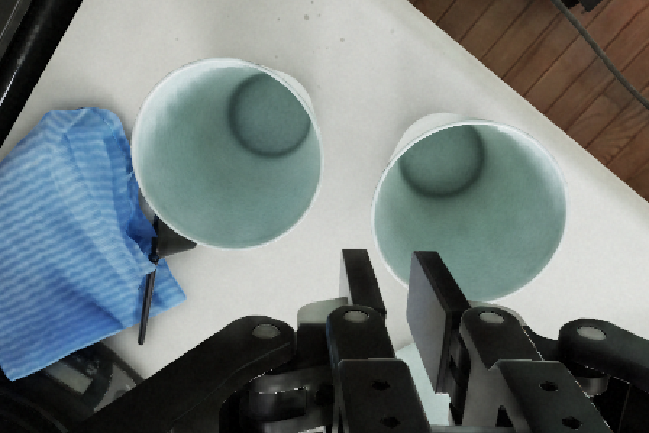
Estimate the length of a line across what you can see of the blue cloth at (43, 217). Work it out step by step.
True size ≈ 14.6 cm
Opposite edges: (11, 149), (101, 340)
Size in pixels = √((101 − 11)² + (340 − 149)²) = 211 px
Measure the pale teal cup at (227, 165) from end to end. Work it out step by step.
True size ≈ 9.0 cm
Opposite edges: (227, 58), (227, 250)
Size in pixels = 250 − 58 = 192 px
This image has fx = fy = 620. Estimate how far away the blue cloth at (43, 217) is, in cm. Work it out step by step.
Distance = focal length × true size / size in pixels = 620 × 14.6 / 211 = 42.9 cm
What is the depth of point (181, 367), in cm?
10.7
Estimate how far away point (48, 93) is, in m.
0.410
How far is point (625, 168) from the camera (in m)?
1.268
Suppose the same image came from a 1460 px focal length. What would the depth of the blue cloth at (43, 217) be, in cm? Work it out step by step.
Distance = focal length × true size / size in pixels = 1460 × 14.6 / 211 = 101.0 cm
